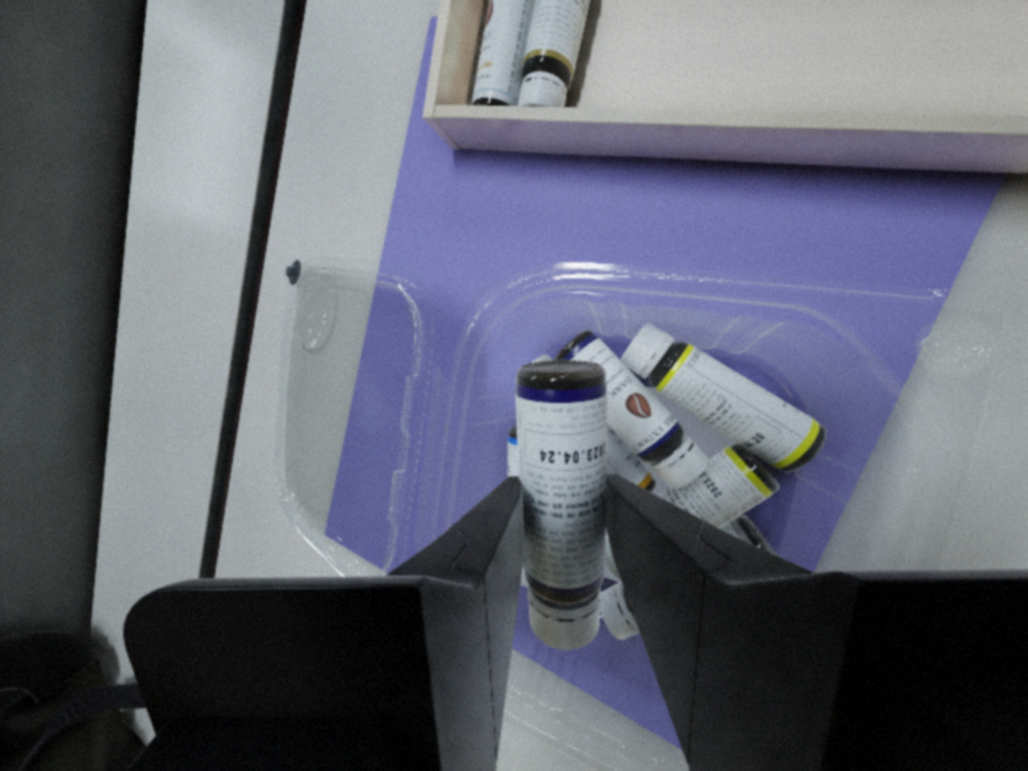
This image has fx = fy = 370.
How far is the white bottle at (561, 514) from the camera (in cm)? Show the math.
Actual span ≈ 6.4 cm
Edges: (561, 360), (561, 603)
Apparent span = 603 - 360 = 243 px
Depth = focal length × actual span / apparent span = 370 × 6.4 / 243 = 9.7 cm
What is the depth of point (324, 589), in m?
0.033
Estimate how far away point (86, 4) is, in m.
0.273
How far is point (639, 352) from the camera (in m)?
0.156
